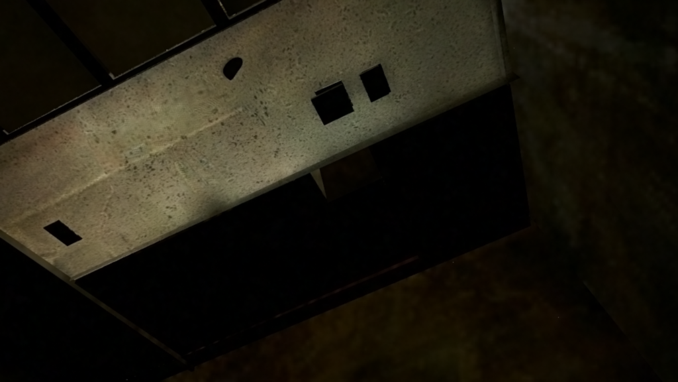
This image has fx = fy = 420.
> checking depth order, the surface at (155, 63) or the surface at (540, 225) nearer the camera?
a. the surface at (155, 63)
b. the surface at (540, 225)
a. the surface at (155, 63)
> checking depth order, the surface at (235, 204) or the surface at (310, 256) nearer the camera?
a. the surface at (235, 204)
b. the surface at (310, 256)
a. the surface at (235, 204)
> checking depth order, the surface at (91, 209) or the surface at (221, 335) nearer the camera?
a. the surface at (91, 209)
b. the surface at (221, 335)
a. the surface at (91, 209)
